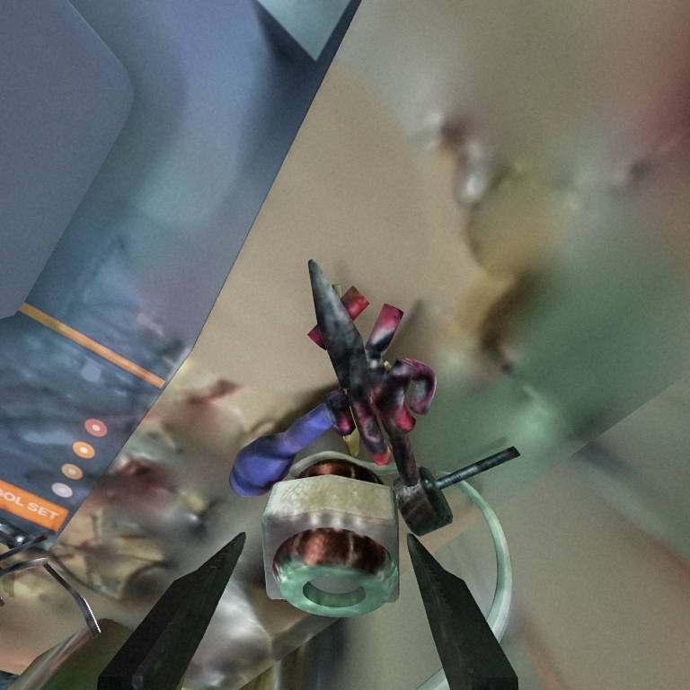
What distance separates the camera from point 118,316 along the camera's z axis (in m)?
0.13

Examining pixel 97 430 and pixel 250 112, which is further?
pixel 97 430

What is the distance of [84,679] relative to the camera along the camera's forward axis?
7.95 inches

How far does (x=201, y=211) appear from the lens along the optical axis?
0.378ft

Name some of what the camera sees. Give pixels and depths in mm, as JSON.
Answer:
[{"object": "motor stator", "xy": [335, 535], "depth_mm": 108}, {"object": "pliers", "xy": [340, 331], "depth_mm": 99}, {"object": "purple handled screwdriver", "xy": [262, 452], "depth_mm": 141}, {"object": "rotor", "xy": [429, 514], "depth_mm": 141}]

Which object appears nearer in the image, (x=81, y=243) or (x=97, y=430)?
(x=81, y=243)

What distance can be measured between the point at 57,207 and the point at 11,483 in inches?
9.05

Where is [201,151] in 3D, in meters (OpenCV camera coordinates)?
(-0.071, -0.096, 0.107)

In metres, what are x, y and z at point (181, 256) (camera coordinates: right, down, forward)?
(-0.092, -0.050, 0.122)

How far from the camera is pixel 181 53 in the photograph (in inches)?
3.79

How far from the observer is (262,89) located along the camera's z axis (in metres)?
0.10

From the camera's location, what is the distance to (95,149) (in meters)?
0.10

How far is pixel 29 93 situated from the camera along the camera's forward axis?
0.07 m

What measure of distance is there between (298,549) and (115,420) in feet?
0.52

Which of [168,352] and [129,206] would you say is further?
[168,352]

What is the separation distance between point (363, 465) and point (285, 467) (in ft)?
0.17

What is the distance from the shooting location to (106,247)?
121mm

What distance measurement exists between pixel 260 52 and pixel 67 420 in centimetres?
25.3
